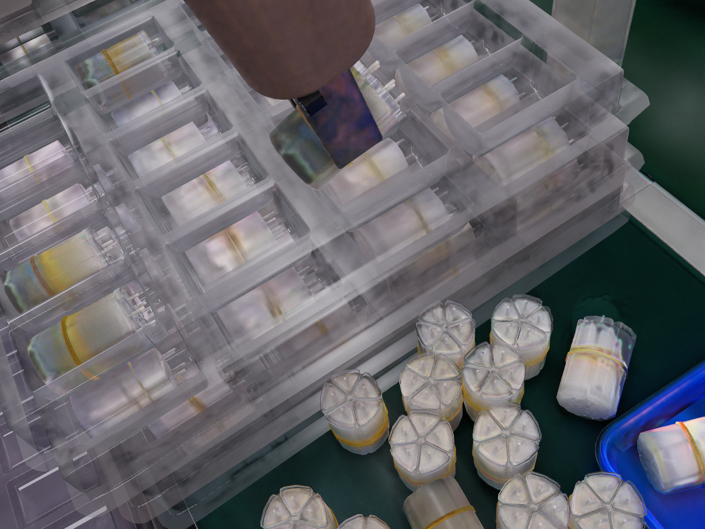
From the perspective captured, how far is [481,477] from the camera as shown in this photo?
44.2cm

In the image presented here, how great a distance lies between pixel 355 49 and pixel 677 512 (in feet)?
1.19

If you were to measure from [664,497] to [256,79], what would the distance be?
37.0cm

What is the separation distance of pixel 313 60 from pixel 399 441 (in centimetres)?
27.3

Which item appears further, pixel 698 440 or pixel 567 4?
pixel 567 4

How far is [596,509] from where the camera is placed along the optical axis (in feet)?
1.22

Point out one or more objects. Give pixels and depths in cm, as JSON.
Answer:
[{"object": "filled clear tray", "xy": [113, 481], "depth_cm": 39.8}]

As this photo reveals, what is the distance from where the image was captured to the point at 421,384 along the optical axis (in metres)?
0.43

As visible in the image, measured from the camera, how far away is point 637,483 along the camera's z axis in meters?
0.43

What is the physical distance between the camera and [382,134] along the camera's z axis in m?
0.34

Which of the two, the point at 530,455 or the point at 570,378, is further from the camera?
the point at 570,378

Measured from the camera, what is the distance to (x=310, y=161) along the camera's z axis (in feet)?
1.07

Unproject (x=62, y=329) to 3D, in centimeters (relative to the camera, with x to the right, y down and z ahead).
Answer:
(-16.1, 3.6, 37.4)

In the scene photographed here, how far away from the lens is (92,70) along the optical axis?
19.67 inches

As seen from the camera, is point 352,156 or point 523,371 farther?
point 523,371

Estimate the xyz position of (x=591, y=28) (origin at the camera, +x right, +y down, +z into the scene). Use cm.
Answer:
(16.3, -16.1, 46.0)

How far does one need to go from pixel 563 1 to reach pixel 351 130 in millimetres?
251

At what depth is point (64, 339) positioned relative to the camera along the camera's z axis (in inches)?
14.58
